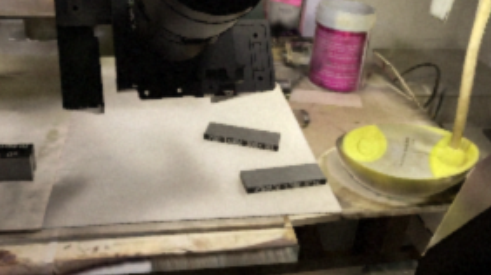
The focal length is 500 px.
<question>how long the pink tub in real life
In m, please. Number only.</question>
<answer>0.17</answer>
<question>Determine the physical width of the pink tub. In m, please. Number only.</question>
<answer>0.09</answer>
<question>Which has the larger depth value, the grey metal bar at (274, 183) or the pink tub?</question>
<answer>pink tub</answer>
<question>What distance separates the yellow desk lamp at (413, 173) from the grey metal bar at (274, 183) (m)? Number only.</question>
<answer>0.27</answer>
